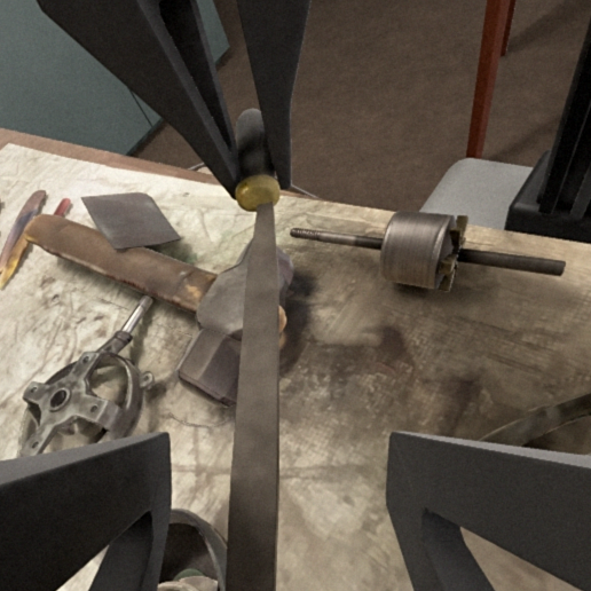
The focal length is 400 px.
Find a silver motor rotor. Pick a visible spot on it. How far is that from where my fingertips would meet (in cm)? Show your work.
Where the fingertips would meet: pixel (279, 467), depth ~ 7.3 cm
Silver motor rotor: pixel (416, 234), depth ~ 21.8 cm
Ahead = object depth - fingertip depth = 21.8 - 7.3 = 14.5 cm
Right of the fingertips ~ 8.6 cm
Down from the fingertips ~ -7.4 cm
Distance = sqrt(ahead**2 + right**2 + down**2) = sqrt(14.5**2 + 8.6**2 + (-7.4)**2) = 18.4 cm
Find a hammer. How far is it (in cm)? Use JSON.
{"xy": [218, 314], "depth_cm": 24.3}
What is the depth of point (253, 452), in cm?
8.0
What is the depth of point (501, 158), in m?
0.955
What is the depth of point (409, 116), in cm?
114.0
